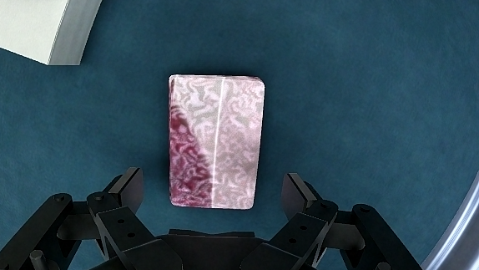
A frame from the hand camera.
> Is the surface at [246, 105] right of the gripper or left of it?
Right.
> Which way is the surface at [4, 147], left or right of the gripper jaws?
Left.
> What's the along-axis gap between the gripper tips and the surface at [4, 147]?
2cm.
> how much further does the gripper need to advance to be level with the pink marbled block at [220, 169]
1cm.
